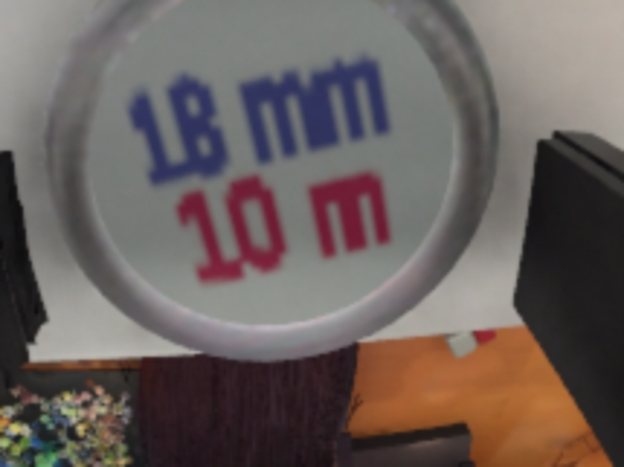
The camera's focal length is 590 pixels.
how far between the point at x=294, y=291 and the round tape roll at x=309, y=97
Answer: Roughly 2.7 cm.
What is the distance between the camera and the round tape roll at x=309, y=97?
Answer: Roughly 7.0 cm.
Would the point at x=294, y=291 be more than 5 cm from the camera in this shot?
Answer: Yes.
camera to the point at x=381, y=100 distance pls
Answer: Roughly 7.1 cm.
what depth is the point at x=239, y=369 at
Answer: Roughly 22.6 cm.
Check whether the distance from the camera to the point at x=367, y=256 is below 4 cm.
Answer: No.
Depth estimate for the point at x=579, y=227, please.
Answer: Roughly 6.7 cm.
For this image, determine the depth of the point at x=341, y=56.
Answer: Roughly 6.9 cm.
